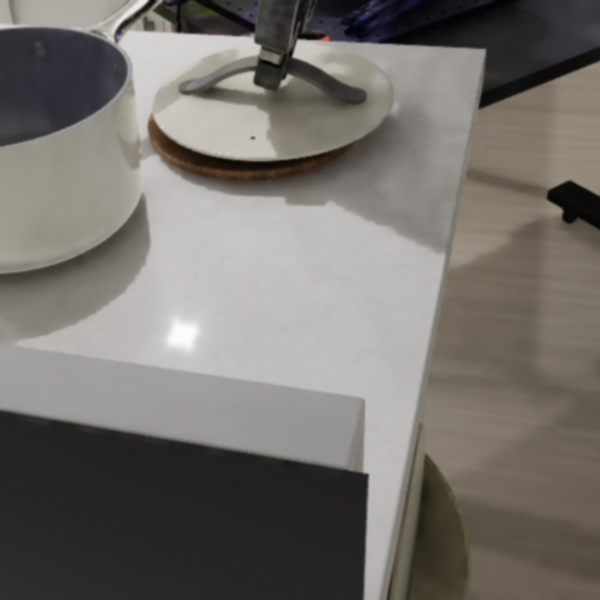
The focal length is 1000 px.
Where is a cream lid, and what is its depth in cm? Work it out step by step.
Pixel: (200, 110)
Endpoints: (152, 108), (394, 95)
Span in the image = √((394 − 152)² + (108 − 95)²) = 242 px
Actual span ≈ 20.1 cm
Depth = focal length × actual span / span in the image = 1000 × 20.1 / 242 = 83.1 cm
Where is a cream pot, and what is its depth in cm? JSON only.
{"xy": [1, 116], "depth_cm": 83.2}
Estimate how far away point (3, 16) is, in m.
2.25
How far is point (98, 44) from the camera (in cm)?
76.7
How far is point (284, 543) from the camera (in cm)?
38.0
